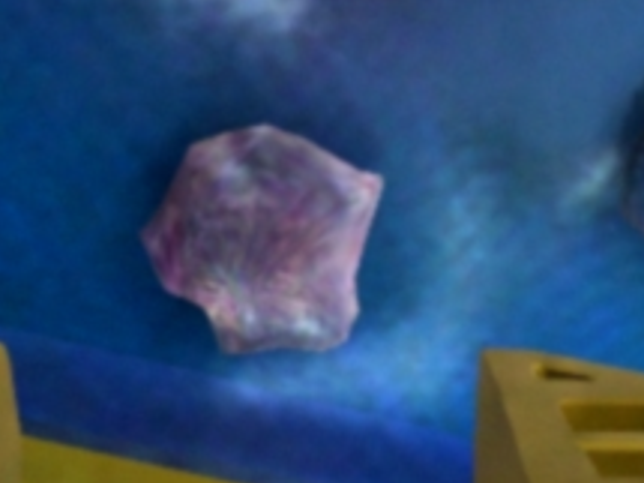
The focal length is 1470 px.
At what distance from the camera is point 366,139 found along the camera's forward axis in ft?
0.59

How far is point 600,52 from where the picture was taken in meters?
0.17

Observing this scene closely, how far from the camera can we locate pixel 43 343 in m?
0.20

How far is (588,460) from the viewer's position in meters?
0.10

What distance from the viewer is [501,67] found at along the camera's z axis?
0.17 meters

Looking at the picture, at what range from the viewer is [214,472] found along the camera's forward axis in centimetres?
19.2

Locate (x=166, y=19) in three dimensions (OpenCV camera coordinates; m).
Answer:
(-0.018, -0.026, 0.172)

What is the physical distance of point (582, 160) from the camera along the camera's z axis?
0.18 meters

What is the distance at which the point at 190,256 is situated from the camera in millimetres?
177

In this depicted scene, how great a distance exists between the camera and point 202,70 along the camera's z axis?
176mm

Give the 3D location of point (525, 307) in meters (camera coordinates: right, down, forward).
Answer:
(0.027, 0.009, 0.196)
